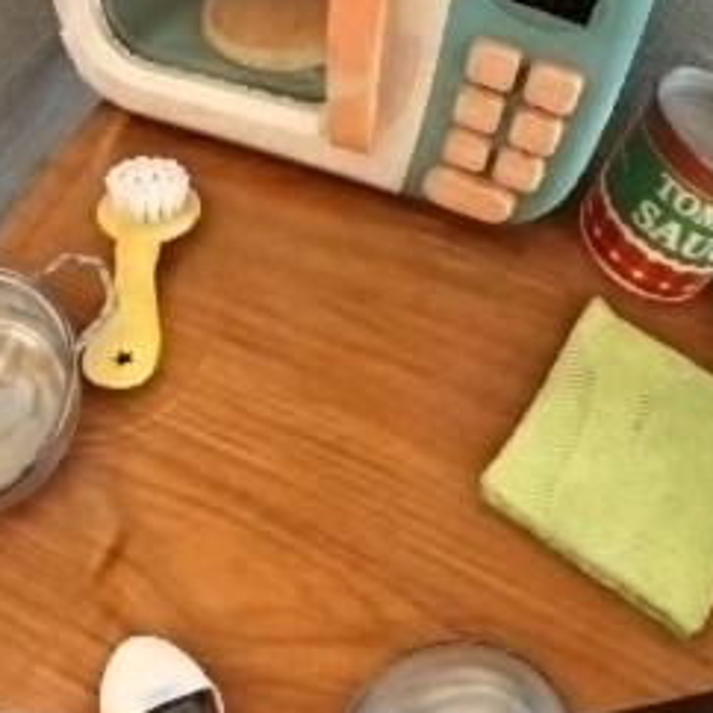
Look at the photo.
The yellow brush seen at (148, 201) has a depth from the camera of 0.272 metres.
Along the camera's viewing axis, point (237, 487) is 0.255 metres out.
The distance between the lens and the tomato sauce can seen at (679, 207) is 0.263 metres.
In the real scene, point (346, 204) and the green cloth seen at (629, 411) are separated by 0.145 metres, point to point.
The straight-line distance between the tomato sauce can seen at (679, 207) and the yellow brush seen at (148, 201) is 0.202 metres.
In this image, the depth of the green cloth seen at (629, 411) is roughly 0.279 metres.
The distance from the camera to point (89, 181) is 0.308 metres.
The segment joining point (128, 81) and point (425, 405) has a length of 0.192 metres.
